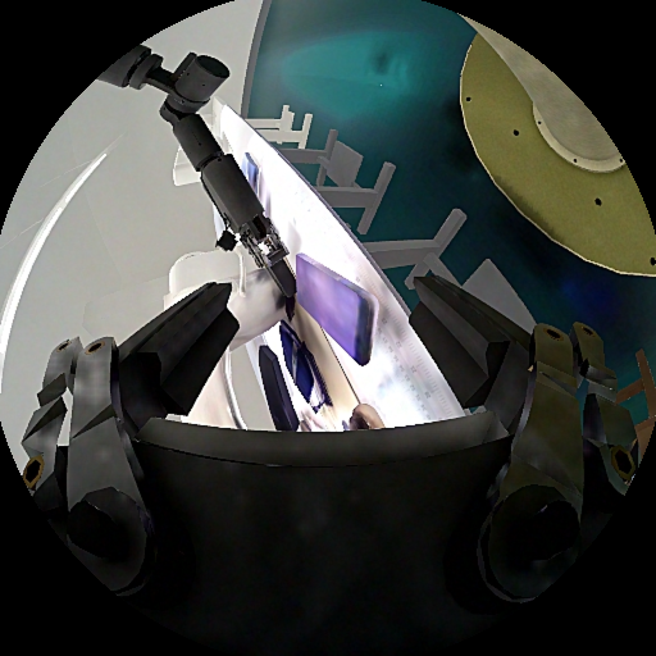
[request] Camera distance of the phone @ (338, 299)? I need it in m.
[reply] Approximately 0.234 m.
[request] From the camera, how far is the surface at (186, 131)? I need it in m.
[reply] Approximately 0.192 m.
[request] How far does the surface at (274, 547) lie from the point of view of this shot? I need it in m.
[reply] Approximately 0.014 m.
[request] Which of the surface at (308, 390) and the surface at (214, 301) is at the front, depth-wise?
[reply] The surface at (214, 301).
